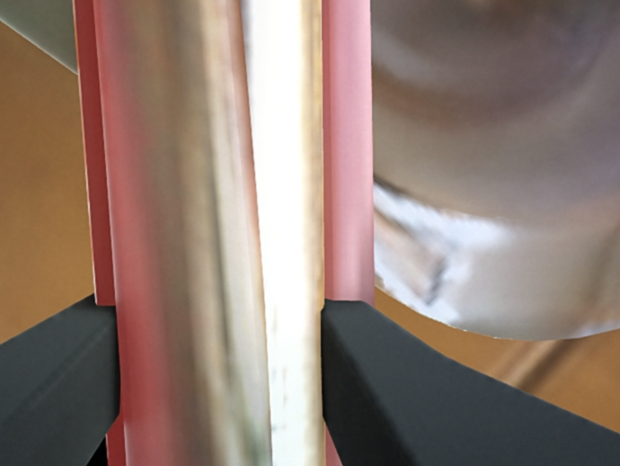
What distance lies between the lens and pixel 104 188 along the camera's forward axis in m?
0.09

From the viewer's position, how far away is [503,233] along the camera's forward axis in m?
0.14

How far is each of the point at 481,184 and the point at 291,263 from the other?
68mm

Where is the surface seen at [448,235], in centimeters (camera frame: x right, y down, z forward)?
(1.8, 0.0, 14.2)

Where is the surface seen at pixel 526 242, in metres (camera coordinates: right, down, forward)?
(0.028, 0.001, 0.141)

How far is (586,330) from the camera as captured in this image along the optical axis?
14.3 centimetres

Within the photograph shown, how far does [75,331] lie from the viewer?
83 mm

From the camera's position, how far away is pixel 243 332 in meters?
0.09

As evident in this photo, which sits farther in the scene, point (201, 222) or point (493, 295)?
point (493, 295)

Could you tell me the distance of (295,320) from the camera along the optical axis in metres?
0.09

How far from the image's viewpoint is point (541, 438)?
58mm

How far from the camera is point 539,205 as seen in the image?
14.6cm

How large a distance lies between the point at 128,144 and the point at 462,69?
0.12m

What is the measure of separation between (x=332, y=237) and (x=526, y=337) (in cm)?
5.5

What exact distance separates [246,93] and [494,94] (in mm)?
108

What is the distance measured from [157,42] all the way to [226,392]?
1.19 inches

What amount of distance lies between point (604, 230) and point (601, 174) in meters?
0.01

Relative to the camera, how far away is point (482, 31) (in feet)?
0.64

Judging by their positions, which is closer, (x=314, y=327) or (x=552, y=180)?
(x=314, y=327)

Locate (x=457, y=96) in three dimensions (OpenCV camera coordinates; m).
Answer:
(0.027, -0.025, 0.193)

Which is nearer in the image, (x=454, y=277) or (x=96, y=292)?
(x=96, y=292)
